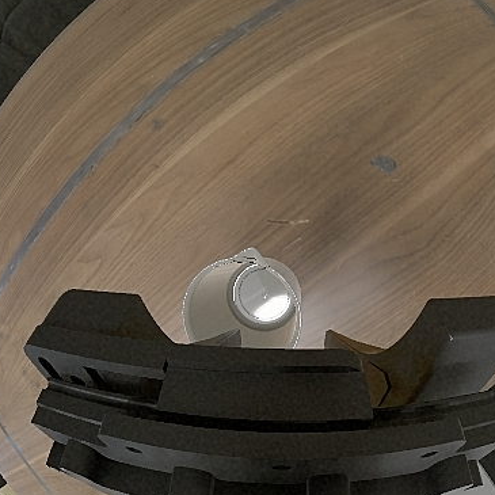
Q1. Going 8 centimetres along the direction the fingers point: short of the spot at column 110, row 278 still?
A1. yes

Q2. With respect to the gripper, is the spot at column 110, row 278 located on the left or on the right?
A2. left

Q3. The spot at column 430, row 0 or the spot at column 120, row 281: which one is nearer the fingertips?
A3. the spot at column 120, row 281

